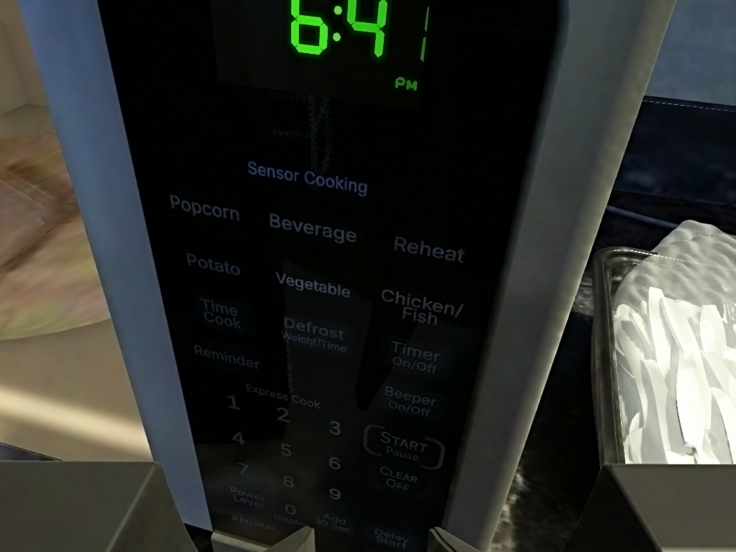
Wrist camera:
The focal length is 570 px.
Which sits in front relative to the camera, the point at [512, 358] or the black tray at [606, 421]?
the point at [512, 358]
Give me the depth of the point at [450, 302]. Answer in mm.
125 millimeters
Could you tell me how far apart the point at [450, 302] and the black tray at [606, 421] really are in mm?
195 millimeters
